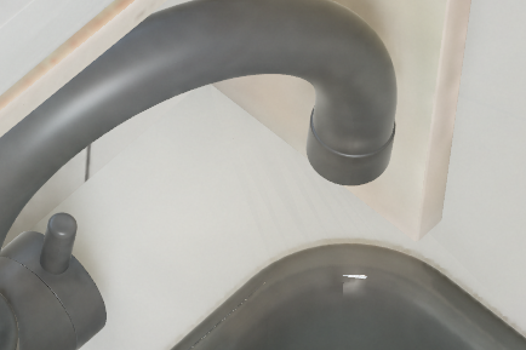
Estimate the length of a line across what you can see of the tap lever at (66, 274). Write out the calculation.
Physical size ≈ 2.9 cm
Edges: (32, 231), (105, 323)
Size in the image = √((105 - 32)² + (323 - 231)²) = 117 px
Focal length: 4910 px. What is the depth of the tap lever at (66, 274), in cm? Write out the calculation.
Distance from the camera = focal length × physical size / size in the image = 4910 × 2.9 / 117 = 121.7 cm
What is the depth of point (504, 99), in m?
1.302
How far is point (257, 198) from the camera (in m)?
1.280
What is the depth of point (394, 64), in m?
1.228
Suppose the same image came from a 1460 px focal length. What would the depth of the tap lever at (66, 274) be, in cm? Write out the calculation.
Distance from the camera = focal length × physical size / size in the image = 1460 × 2.9 / 117 = 36.2 cm
